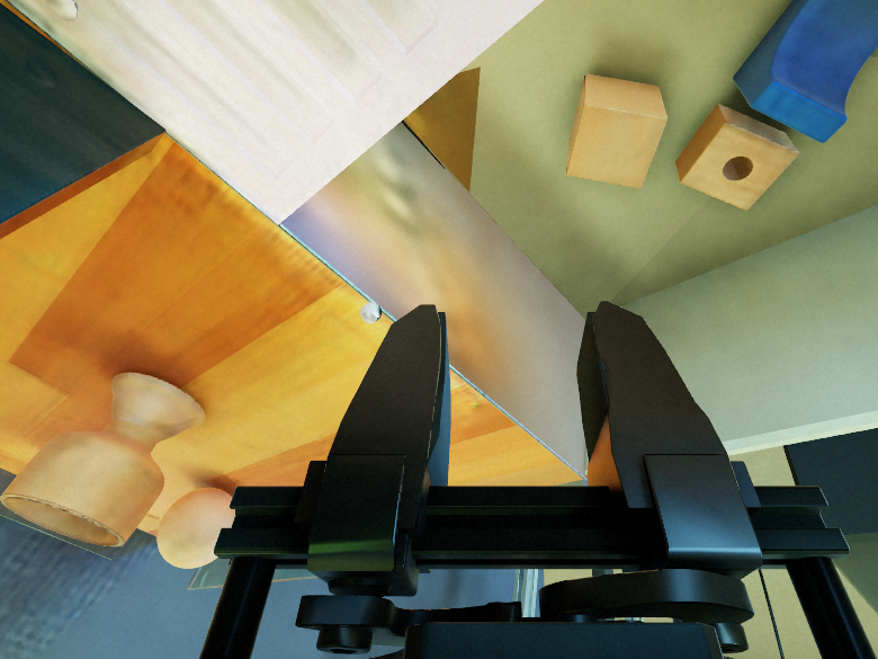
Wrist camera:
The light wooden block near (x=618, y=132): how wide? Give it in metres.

I'd put it at 0.034 m.

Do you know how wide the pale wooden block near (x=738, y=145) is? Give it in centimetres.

That'd be about 3.5 cm.

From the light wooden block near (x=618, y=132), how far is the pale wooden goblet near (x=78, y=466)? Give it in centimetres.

Around 23.7 cm, point to point.

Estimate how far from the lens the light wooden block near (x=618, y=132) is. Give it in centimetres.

That's 16.7 cm.

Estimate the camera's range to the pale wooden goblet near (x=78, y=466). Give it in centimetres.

Close to 18.0 cm.

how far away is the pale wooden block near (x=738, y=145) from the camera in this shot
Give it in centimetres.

It's 17.6 cm away.

